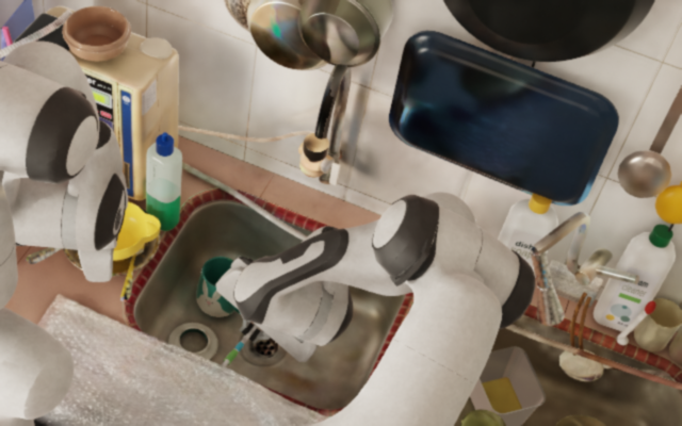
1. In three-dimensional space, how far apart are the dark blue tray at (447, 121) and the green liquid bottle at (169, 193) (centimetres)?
Just about 48cm.
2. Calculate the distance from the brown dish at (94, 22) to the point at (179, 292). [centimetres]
About 52cm apart.
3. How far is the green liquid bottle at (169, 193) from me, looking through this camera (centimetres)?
Estimated at 189cm.
